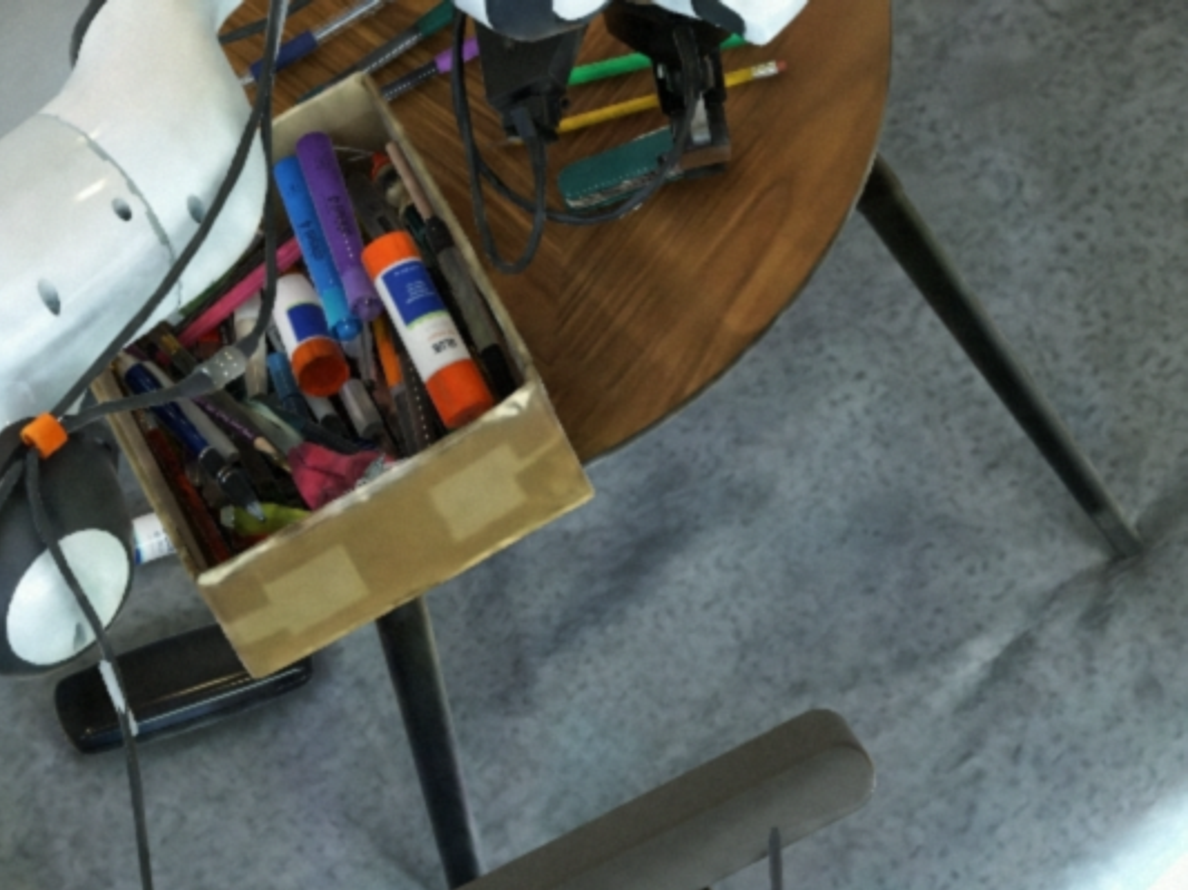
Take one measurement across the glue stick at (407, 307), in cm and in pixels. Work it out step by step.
Physical span ~ 2.7 cm
Edges: (390, 316), (438, 292)
Span in the image = sqrt((438 - 390)**2 + (316 - 292)**2) = 54 px
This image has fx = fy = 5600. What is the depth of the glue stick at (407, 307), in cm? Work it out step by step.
Distance = focal length * physical span / span in the image = 5600 * 2.7 / 54 = 280.0 cm
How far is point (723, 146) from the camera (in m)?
2.81
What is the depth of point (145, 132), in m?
2.52
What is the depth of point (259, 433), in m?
2.85
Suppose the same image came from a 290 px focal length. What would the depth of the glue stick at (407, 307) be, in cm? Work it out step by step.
Distance = focal length * physical span / span in the image = 290 * 2.7 / 54 = 14.5 cm
